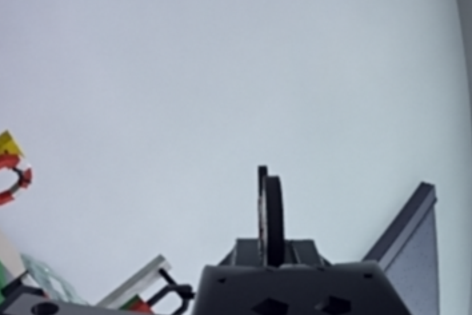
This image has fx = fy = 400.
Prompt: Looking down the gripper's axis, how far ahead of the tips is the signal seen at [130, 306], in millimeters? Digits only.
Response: 54

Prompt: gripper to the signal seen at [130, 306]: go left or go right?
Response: left

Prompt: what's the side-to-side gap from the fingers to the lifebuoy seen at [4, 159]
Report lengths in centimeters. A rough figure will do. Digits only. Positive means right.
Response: -22

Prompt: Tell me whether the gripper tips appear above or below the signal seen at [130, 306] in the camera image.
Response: above

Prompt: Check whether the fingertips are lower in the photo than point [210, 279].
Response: no

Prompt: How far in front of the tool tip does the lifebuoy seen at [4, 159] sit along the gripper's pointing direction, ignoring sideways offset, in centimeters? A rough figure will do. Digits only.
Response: 15

